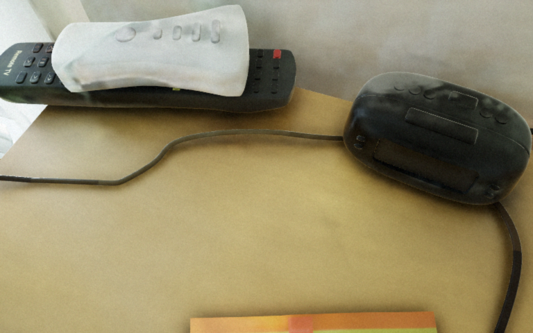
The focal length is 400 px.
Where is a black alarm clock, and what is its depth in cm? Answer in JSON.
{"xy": [424, 135], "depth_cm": 22.3}
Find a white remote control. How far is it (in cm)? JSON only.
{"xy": [103, 62], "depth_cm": 24.8}
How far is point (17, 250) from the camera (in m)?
0.234
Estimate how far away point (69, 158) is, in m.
0.268
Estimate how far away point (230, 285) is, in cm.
22.1
